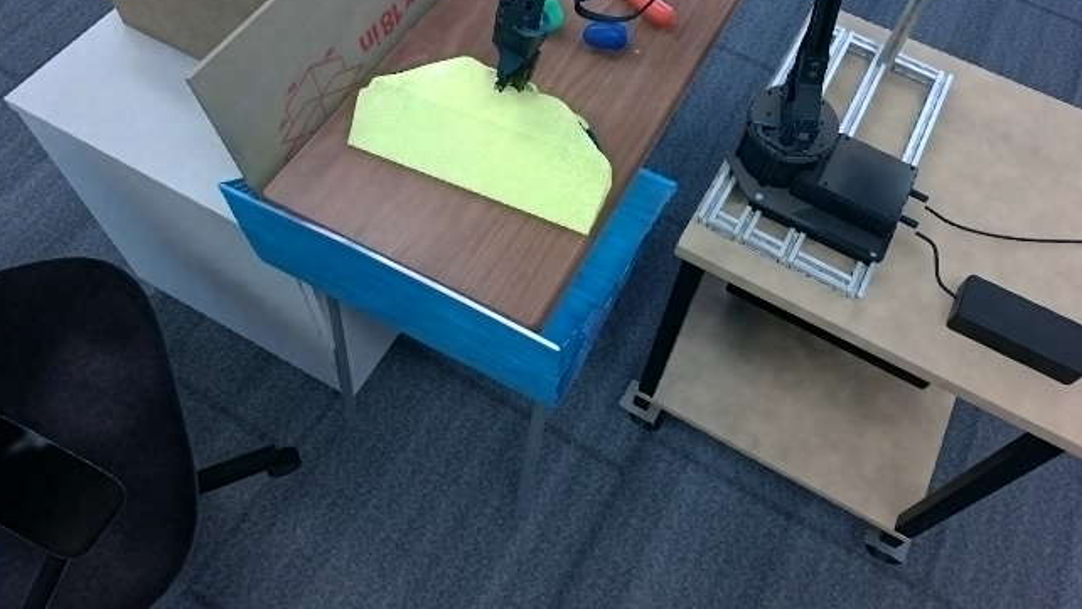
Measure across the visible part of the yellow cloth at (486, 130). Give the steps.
Real span ≈ 29.9 cm
Edges: (369, 85), (611, 178)
Span in the image = √((611 - 369)² + (178 - 85)²) = 259 px
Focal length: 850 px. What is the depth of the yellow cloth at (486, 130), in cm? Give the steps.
Distance from the camera = focal length · real span / span in the image = 850 · 29.9 / 259 = 98.1 cm
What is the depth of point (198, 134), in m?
1.113
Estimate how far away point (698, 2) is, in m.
1.151
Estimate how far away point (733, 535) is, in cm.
140.0
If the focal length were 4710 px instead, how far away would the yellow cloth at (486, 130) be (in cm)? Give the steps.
Distance from the camera = focal length · real span / span in the image = 4710 · 29.9 / 259 = 543.7 cm
